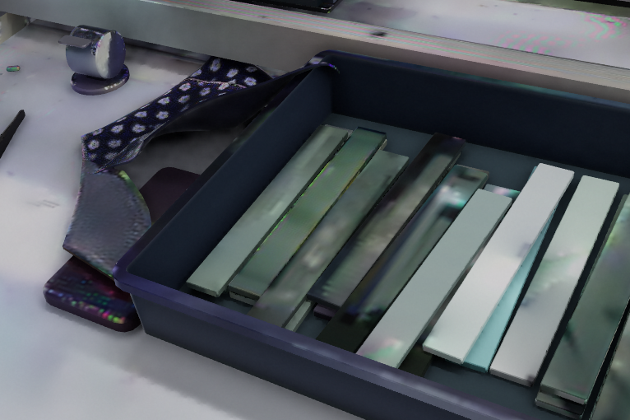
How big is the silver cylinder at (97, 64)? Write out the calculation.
Real span ≈ 6.0 cm
Edge pixels: (86, 25), (106, 93)
Span in pixels = √((106 − 86)² + (93 − 25)²) = 71 px
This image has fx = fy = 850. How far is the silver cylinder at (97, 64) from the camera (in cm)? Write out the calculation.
Depth = focal length × real span ÷ span in pixels = 850 × 6.0 ÷ 71 = 71.8 cm
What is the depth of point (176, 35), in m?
0.74
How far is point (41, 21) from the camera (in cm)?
87.6
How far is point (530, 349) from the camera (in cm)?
47.9
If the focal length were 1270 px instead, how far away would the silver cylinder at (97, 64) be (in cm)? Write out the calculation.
Depth = focal length × real span ÷ span in pixels = 1270 × 6.0 ÷ 71 = 107.3 cm
